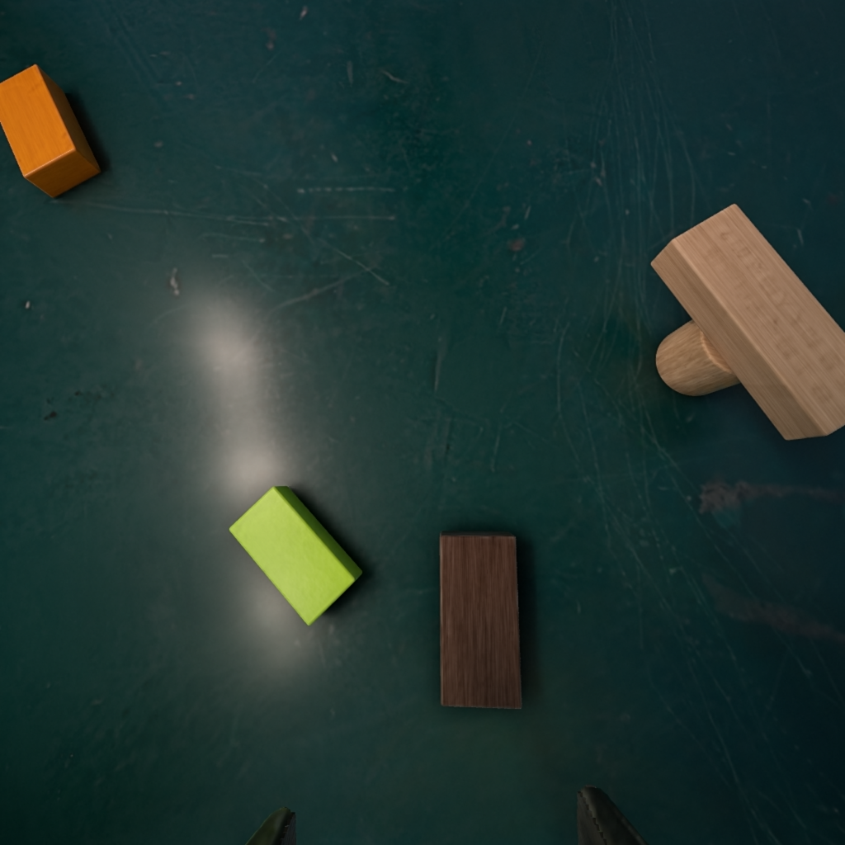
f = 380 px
How far is the orange wood block at (28, 110) beyond where the jaws currently end, along the gripper axis? Roughly is fine. About 0.14 m.
How far does the green block at (291, 556) sit from the gripper fingertips? Roughly is fine. About 0.09 m.
Can you tell which is nearer the fingertips, the dark brown wood block at (466, 667) or the spot at (748, 457)? The dark brown wood block at (466, 667).
